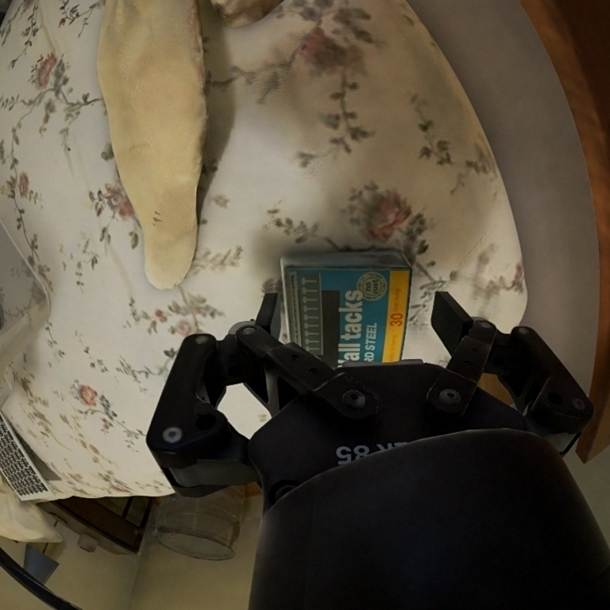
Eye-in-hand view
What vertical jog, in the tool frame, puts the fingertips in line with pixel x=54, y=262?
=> 0.013 m up
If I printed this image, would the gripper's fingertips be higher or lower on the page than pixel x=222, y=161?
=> Lower
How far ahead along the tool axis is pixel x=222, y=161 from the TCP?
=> 0.040 m
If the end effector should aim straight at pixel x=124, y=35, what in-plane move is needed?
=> 0.142 m left; 0.175 m up
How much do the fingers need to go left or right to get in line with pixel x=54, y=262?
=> 0.273 m left
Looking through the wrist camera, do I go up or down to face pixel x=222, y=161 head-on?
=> Up
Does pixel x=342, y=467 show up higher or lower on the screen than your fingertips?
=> Lower
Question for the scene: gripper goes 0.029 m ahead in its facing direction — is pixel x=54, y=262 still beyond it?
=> Yes
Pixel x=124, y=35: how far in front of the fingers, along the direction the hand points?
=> 0.012 m
